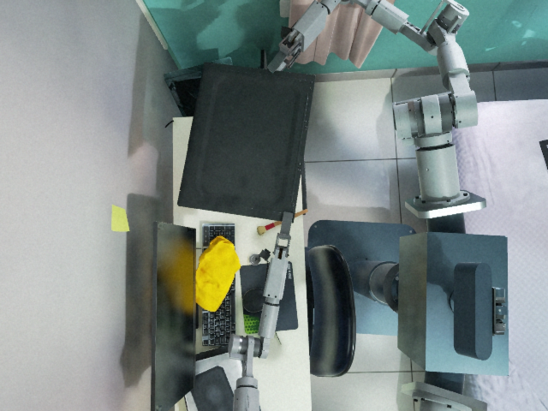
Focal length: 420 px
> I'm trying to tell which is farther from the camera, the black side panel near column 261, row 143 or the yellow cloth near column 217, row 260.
The yellow cloth
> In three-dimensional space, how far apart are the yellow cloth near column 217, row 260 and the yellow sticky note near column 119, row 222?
0.39 meters
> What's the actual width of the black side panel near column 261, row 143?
0.31 meters
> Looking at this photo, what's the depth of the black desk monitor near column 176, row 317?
1.30 meters
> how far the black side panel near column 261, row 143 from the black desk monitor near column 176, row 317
0.60 meters
